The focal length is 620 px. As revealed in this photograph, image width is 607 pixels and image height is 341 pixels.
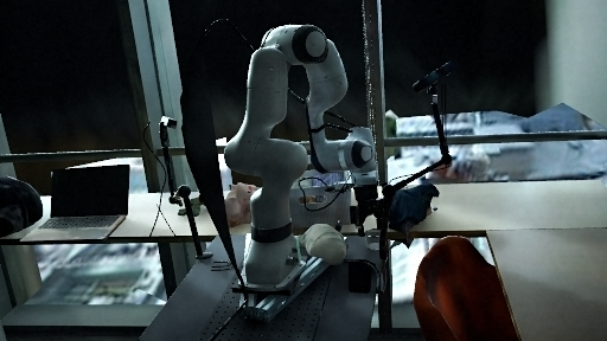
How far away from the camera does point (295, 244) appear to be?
179.4 centimetres

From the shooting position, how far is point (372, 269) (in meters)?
1.875

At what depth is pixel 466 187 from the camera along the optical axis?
249.3 cm

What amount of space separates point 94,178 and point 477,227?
4.972ft

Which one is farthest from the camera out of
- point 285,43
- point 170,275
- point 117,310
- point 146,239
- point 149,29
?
point 117,310

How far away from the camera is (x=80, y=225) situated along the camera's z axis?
2.424 metres

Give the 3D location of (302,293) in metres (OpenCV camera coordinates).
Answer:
(-0.002, 0.350, 1.772)

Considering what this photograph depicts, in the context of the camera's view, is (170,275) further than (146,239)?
Yes

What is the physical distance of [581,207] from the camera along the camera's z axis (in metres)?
2.216

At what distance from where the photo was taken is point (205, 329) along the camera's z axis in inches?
64.58

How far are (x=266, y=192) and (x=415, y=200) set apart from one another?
662mm

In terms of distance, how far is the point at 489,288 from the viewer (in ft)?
6.764

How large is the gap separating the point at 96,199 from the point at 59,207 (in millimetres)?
162

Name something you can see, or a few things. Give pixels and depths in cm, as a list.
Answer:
- dark blue cloth [408, 211]: 210.8 cm
- laptop [96, 190]: 252.6 cm
- flat black rectangle [357, 283]: 179.2 cm

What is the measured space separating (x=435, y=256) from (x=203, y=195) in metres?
0.741

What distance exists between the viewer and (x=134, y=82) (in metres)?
2.634

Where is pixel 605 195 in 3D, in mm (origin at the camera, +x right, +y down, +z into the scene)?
(1118, 94, 2298)

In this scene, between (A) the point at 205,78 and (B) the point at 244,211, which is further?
(B) the point at 244,211
